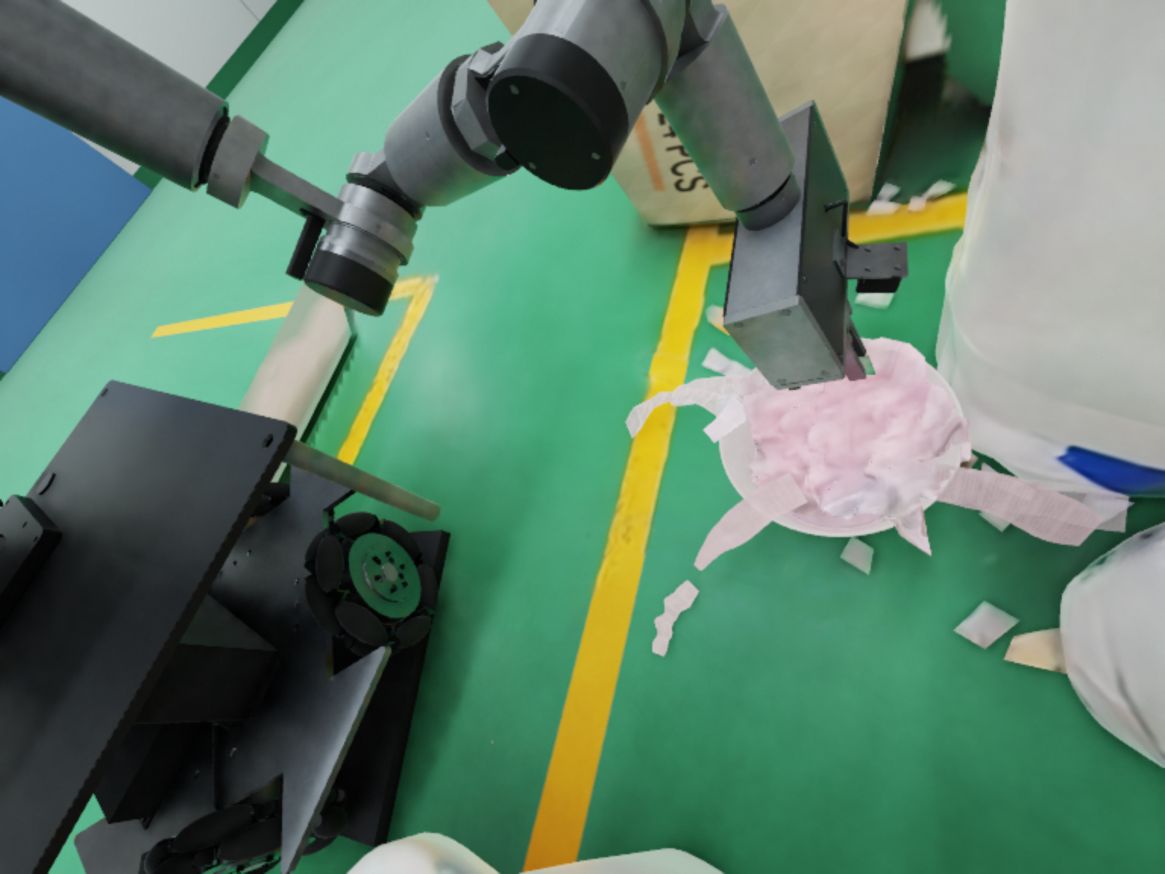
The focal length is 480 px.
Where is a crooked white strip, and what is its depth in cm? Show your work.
Pixel: (660, 645)
Opposite edges: (652, 649), (689, 581)
Size in the image = √((689 - 652)² + (649 - 581)²) = 77 px
True size ≈ 7.9 cm
Depth = focal length · true size / size in the image = 480 · 7.9 / 77 = 49.2 cm
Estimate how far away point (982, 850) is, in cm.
33.5
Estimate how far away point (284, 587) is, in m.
0.577
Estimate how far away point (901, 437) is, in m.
0.407
